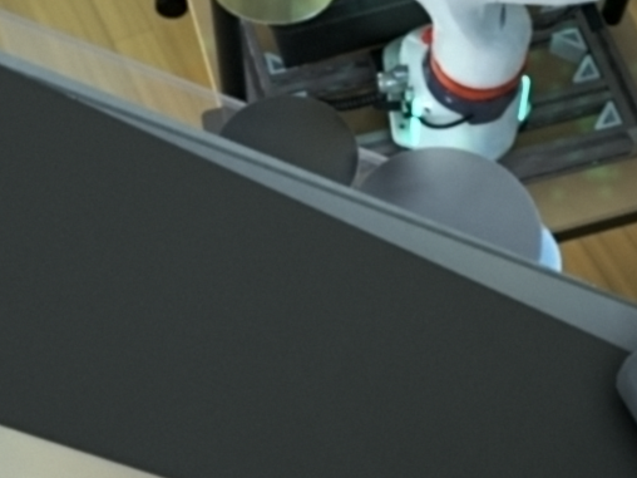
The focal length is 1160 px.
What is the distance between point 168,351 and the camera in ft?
1.066

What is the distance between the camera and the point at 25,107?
36.3cm

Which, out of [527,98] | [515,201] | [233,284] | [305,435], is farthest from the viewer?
[527,98]

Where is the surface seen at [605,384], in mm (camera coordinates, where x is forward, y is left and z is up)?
(320, -80, -41)

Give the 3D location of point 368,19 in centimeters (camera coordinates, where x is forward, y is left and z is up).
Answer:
(150.5, -6.4, 28.5)

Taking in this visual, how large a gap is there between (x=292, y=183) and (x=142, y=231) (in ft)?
0.154

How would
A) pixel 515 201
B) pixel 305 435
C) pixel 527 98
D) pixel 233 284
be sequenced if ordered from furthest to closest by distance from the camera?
pixel 527 98 → pixel 515 201 → pixel 233 284 → pixel 305 435

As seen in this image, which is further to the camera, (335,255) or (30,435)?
(335,255)

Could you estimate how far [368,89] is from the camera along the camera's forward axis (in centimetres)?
159.8

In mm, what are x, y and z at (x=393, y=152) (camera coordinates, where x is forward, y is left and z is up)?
(1514, -98, 113)

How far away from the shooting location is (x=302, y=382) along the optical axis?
321 millimetres

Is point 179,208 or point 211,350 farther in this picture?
point 179,208

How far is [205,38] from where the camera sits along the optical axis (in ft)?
5.363

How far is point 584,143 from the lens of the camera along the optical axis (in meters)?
1.528

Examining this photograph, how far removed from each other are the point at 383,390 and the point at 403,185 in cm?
17.5

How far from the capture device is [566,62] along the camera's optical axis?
5.327ft

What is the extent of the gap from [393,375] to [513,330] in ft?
0.122

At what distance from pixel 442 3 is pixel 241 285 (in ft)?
3.060

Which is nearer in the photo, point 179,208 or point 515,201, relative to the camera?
point 179,208

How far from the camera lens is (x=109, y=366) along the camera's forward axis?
1.059 feet

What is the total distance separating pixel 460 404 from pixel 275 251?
0.070m

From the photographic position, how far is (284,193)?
0.349 metres

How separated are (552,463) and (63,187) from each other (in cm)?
16.3
